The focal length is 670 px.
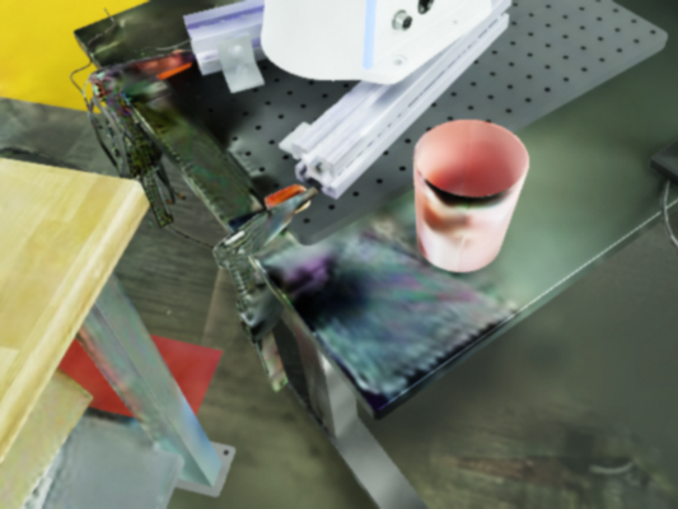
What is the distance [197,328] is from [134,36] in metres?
0.786

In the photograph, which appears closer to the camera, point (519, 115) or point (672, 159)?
point (672, 159)

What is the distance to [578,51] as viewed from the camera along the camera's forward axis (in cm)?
68.6

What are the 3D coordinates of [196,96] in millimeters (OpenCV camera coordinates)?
(-143, -159, 680)

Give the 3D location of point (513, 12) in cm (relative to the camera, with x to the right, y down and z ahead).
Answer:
(19.2, -26.7, 73.5)

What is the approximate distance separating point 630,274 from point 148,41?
1.133 metres

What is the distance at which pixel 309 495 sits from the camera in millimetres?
1212

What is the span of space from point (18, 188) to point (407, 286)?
39.4cm

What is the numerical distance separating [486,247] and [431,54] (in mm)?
198

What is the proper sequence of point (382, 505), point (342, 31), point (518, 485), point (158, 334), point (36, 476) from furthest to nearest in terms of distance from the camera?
point (158, 334) > point (518, 485) > point (382, 505) > point (36, 476) > point (342, 31)

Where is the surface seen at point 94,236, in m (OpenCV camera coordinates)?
(-0.221, -0.017, 0.615)

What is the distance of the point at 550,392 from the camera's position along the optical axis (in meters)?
1.301

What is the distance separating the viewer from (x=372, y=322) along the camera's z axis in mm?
519

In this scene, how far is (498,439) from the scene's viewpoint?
49.26 inches

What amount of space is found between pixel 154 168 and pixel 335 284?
12.87 inches

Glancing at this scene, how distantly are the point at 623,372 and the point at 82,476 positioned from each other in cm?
101.2

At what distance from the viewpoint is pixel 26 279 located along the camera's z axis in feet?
1.937

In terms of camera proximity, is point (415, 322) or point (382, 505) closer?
point (415, 322)

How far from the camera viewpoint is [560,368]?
4.365ft

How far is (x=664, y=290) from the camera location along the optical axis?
56.05 inches

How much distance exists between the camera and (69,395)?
1.043m

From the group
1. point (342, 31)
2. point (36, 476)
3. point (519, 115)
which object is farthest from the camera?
point (36, 476)

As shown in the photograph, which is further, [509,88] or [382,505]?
[382,505]
